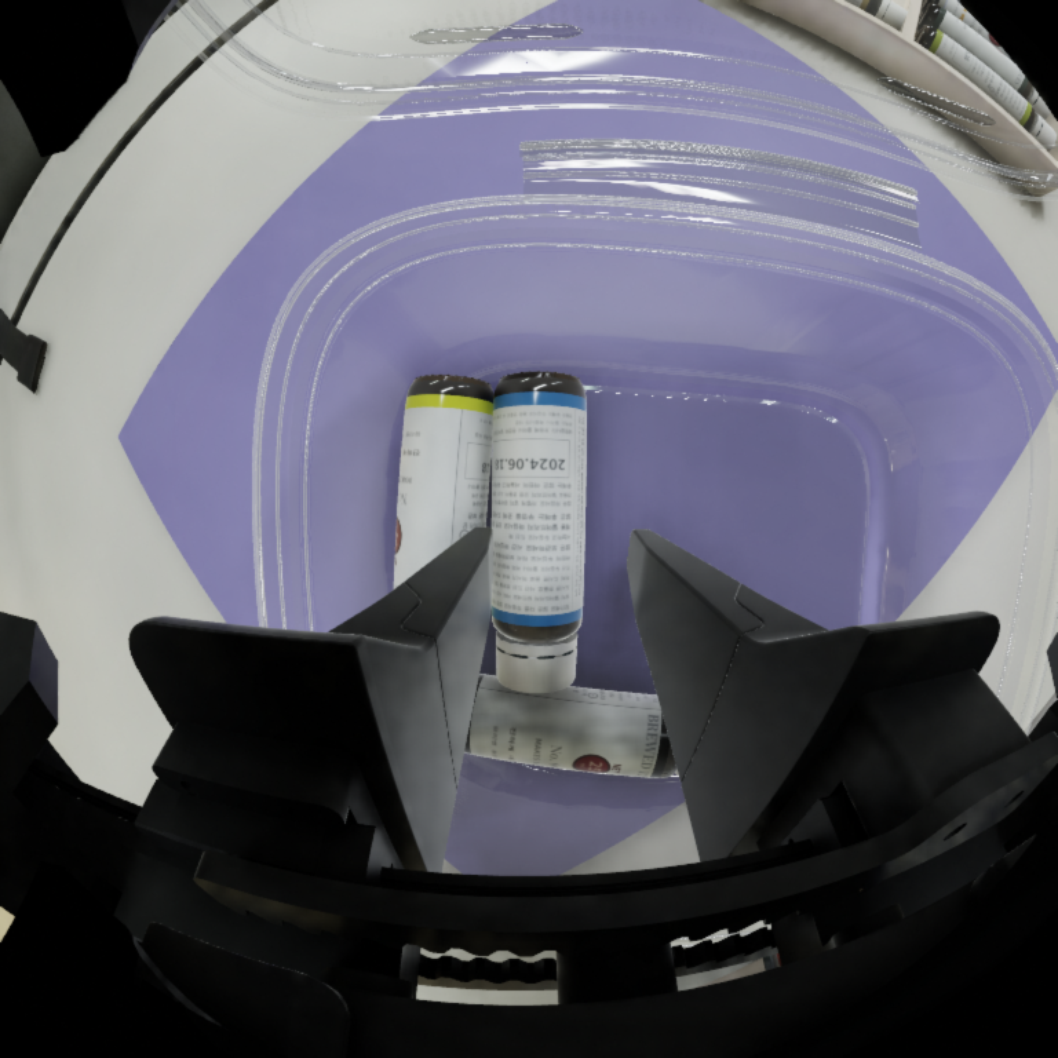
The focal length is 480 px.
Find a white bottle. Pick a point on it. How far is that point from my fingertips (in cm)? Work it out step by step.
Where the fingertips would meet: at (561, 549), depth: about 11.3 cm
White bottle: at (557, 442), depth: about 11.1 cm
Forward = object depth - fingertip depth = 11.1 - 11.3 = -0.2 cm
Right of the fingertips: about -0.1 cm
Down from the fingertips: about -2.5 cm
Total distance = sqrt(forward^2 + right^2 + down^2) = sqrt((-0.2)^2 + (-0.1)^2 + (-2.5)^2) = 2.5 cm
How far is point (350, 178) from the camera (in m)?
0.14
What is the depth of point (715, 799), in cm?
6.6
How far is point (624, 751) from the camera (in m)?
0.11
